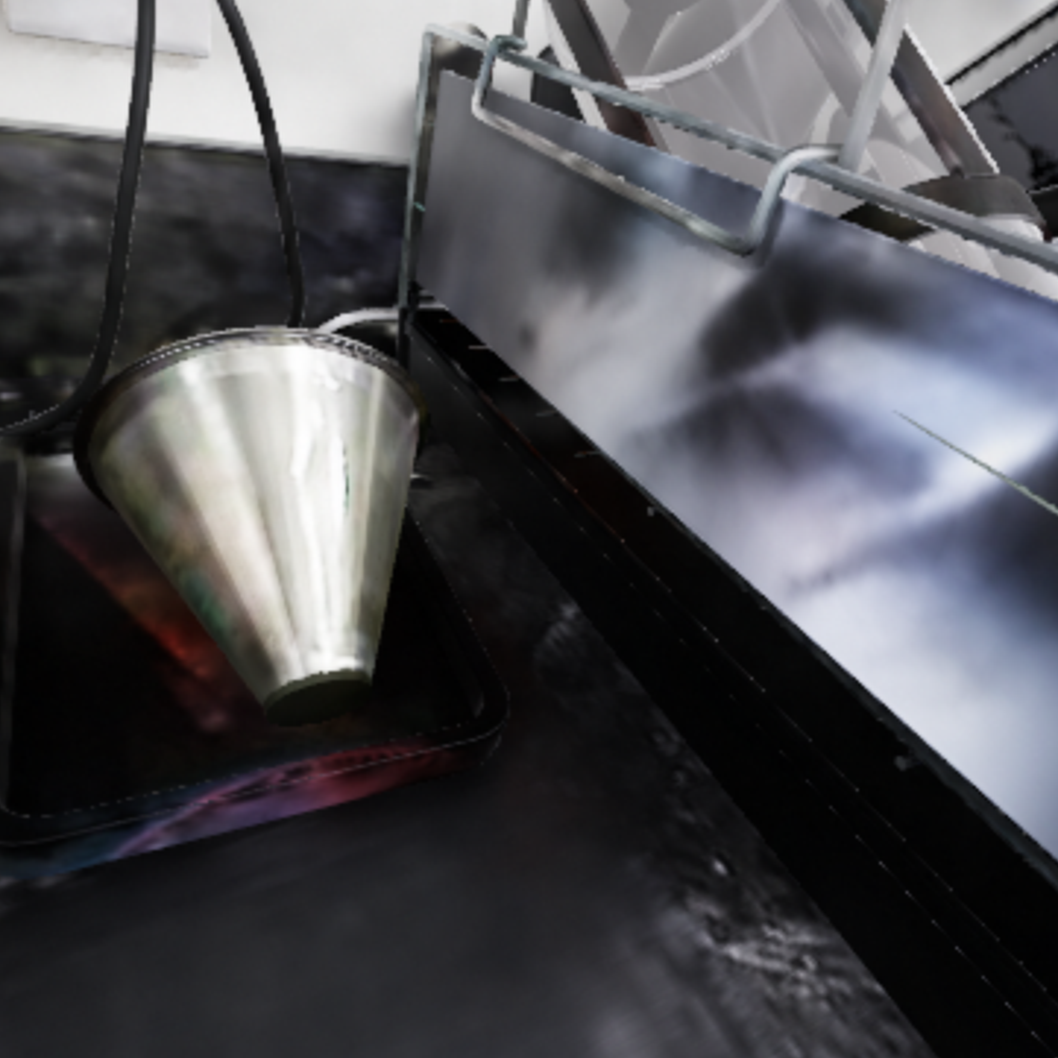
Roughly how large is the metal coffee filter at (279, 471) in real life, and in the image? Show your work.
True span ≈ 8.6 cm
Opposite edges: (179, 342), (384, 606)
Span in the image = √((384 - 179)² + (606 - 342)²) = 334 px
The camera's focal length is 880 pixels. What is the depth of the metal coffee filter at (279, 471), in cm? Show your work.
Depth = focal length × true span / span in the image = 880 × 8.6 / 334 = 22.7 cm
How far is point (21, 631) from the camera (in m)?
0.247
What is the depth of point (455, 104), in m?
0.332
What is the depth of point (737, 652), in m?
0.290
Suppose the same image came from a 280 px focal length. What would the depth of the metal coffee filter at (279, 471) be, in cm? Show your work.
Depth = focal length × true span / span in the image = 280 × 8.6 / 334 = 7.2 cm
